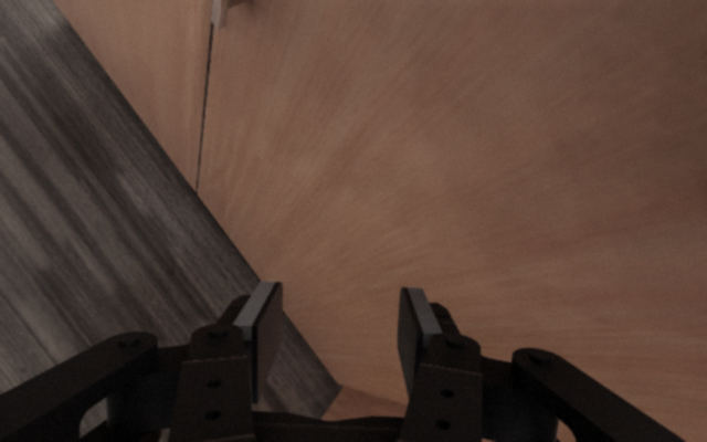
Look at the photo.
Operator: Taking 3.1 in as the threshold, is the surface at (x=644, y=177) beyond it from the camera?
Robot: yes
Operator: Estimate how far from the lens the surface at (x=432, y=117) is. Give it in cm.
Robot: 25.3 cm
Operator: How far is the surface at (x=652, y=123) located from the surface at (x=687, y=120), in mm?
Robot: 11 mm
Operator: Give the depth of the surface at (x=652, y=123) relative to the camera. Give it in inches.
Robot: 6.6 in
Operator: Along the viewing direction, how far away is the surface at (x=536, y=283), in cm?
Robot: 26.6 cm
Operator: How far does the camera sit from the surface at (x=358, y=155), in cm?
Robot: 33.6 cm
